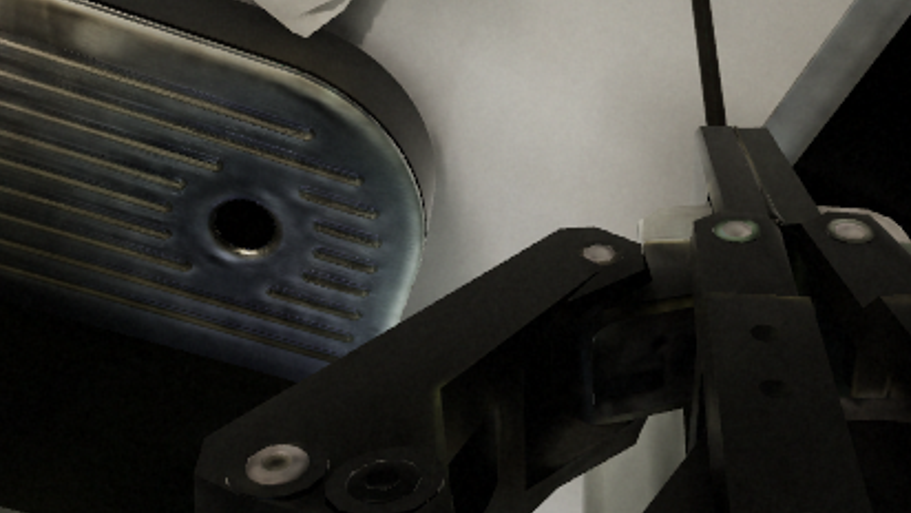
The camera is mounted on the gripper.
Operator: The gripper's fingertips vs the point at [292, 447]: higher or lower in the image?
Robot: Higher.
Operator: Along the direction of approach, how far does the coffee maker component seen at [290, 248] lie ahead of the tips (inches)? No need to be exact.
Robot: 5 in.
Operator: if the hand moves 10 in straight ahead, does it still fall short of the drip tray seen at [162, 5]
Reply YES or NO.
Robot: NO.
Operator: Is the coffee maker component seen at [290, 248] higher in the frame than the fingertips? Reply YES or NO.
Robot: NO.
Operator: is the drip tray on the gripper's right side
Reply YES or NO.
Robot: NO.
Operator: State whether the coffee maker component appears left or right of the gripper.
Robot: Left.
